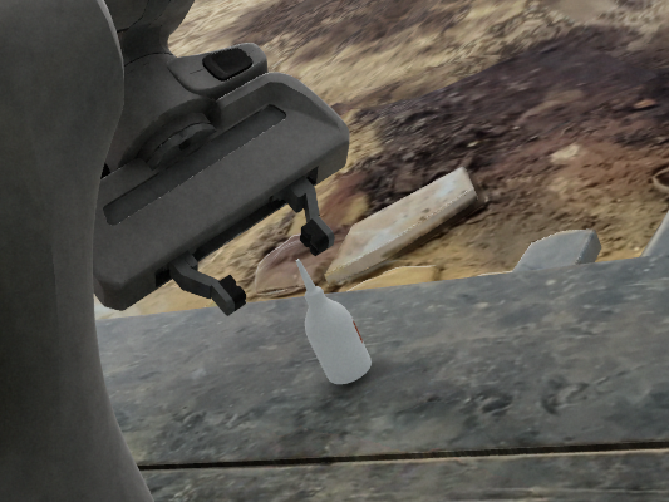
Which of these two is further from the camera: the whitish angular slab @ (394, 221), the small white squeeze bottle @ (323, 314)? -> the whitish angular slab
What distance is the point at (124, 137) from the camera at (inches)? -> 37.5 inches
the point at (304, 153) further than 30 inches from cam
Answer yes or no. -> yes
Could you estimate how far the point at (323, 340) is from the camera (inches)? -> 36.1 inches
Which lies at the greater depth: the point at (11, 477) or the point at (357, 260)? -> the point at (357, 260)
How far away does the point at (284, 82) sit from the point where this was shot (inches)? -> 39.1 inches
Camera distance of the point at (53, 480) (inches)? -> 17.5 inches
